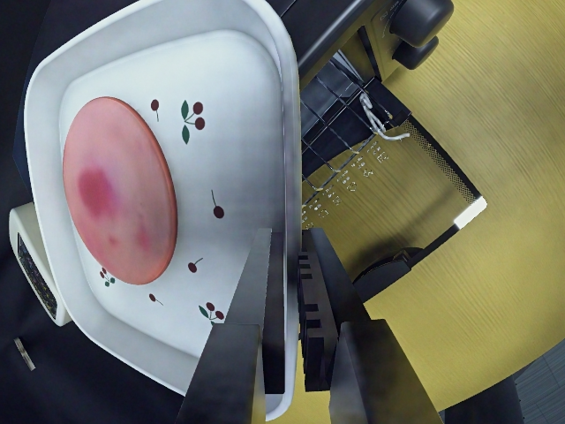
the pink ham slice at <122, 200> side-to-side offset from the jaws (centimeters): 6.6 left
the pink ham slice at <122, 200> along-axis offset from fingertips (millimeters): 29
